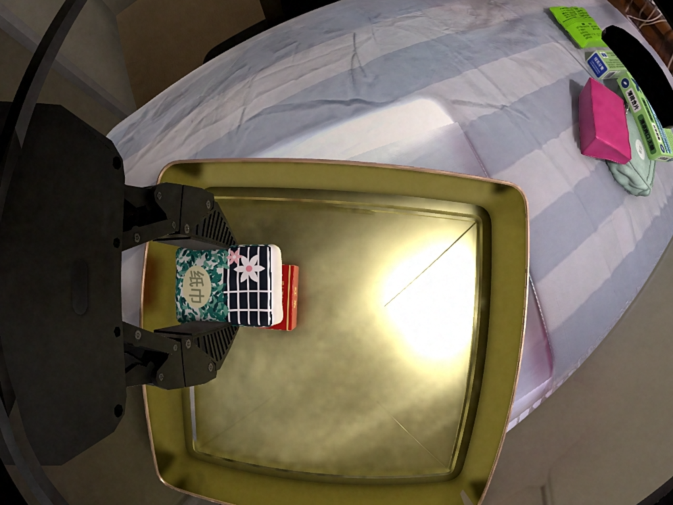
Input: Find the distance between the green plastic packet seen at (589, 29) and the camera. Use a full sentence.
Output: The green plastic packet seen at (589, 29) appears at a camera distance of 25.9 centimetres.
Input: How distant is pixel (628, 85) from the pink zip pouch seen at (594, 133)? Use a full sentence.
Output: The pink zip pouch seen at (594, 133) and pixel (628, 85) sit about 14.2 centimetres from each other.
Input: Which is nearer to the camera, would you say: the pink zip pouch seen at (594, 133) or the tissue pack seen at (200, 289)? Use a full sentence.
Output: Measured from the camera, the closer of the pink zip pouch seen at (594, 133) and the tissue pack seen at (200, 289) is the tissue pack.
